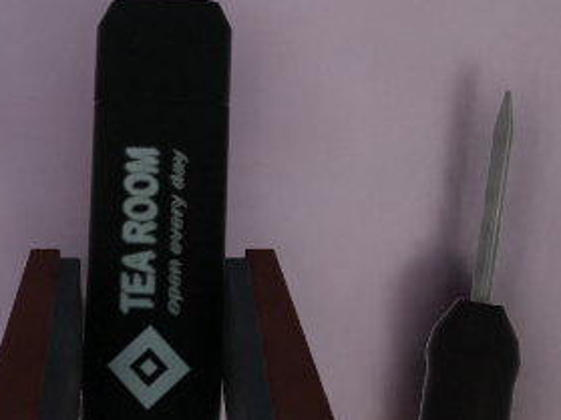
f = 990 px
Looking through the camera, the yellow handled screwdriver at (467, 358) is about one hundred eighty millimetres away.
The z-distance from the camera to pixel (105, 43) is one hundred forty-six millimetres.
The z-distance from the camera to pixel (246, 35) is two hundred three millimetres.
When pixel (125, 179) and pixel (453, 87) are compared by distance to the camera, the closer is pixel (125, 179).
